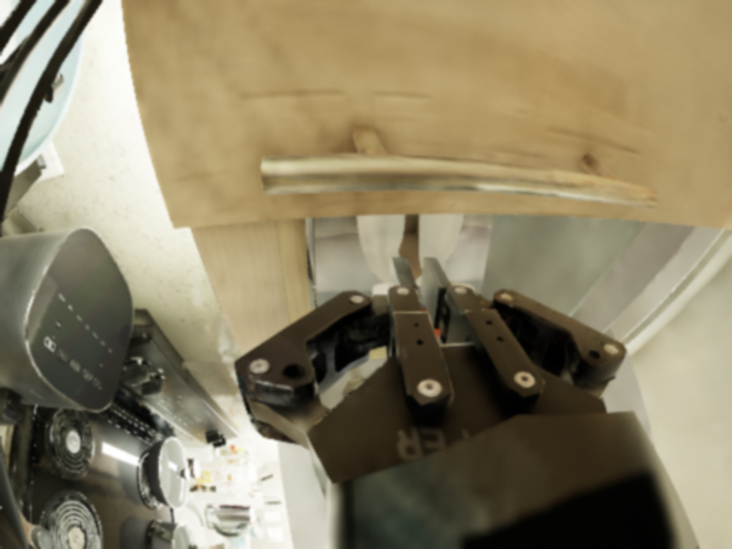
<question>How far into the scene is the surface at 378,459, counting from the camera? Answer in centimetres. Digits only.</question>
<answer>6</answer>
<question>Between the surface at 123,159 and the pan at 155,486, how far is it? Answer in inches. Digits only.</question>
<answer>37</answer>
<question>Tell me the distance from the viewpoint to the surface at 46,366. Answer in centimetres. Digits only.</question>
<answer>26</answer>
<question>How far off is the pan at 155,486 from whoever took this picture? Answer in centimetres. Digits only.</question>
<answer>70</answer>
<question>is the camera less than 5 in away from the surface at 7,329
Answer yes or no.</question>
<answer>No.</answer>
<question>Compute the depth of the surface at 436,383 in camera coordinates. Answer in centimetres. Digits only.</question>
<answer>7</answer>
